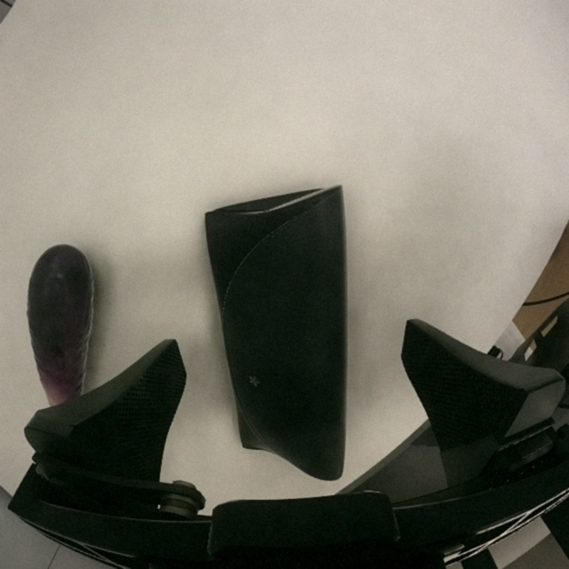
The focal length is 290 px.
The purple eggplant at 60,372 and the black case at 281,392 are 0.142 m apart.
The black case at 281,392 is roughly 0.061 m across.
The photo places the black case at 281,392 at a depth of 0.132 m.
